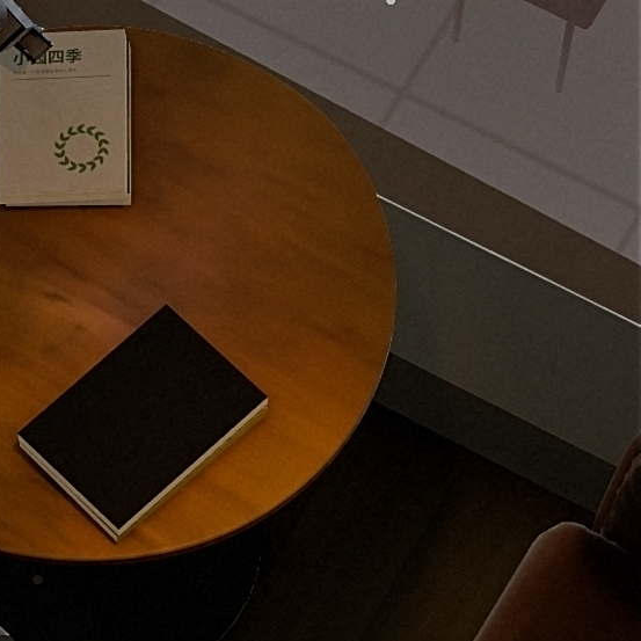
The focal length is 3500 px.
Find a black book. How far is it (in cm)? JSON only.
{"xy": [164, 384], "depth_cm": 397.2}
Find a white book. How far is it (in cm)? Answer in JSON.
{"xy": [85, 82], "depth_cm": 410.4}
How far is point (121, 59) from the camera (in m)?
4.115
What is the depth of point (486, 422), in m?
4.693
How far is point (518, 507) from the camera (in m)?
4.756
